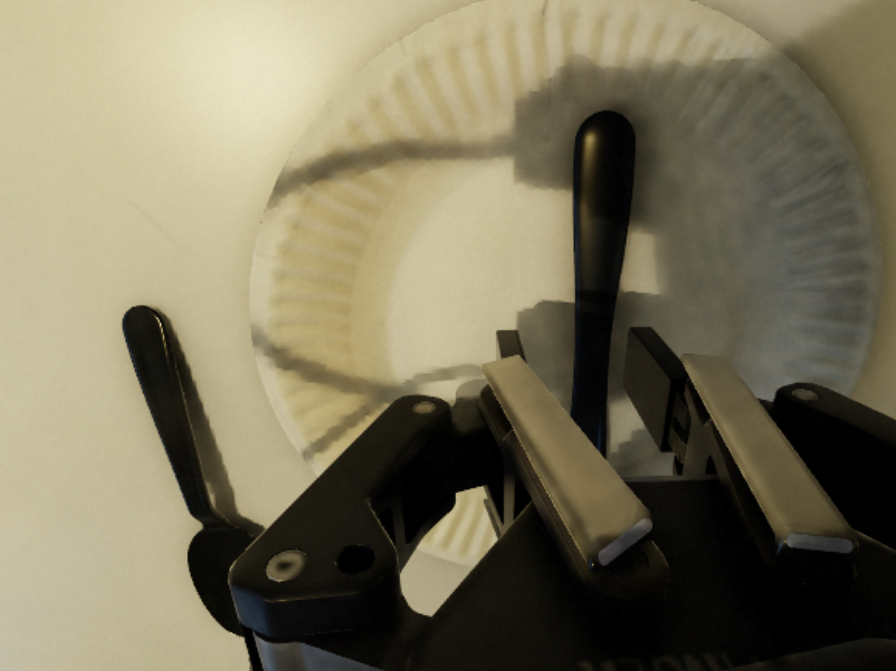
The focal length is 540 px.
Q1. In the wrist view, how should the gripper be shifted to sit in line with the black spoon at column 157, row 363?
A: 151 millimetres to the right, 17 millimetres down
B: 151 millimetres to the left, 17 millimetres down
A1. B

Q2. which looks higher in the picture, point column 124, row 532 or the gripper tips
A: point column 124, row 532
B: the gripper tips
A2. B

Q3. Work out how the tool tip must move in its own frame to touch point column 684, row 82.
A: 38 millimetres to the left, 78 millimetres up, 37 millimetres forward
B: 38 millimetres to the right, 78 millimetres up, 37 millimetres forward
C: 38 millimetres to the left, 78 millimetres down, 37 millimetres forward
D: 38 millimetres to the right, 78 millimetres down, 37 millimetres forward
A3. B

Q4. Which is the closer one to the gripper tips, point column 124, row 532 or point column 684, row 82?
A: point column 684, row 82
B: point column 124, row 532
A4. A

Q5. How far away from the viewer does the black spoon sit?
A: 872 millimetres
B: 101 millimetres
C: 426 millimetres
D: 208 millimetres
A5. D

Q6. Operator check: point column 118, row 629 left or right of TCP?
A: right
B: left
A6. B

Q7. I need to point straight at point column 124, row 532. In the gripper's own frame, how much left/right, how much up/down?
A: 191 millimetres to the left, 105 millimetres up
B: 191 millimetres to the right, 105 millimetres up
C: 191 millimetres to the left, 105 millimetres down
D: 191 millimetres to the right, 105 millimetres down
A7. C

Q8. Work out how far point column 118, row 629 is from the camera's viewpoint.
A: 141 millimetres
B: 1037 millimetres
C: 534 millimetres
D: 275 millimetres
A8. D

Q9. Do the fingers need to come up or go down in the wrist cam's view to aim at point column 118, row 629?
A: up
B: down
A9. B

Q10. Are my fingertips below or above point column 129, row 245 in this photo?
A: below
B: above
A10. A

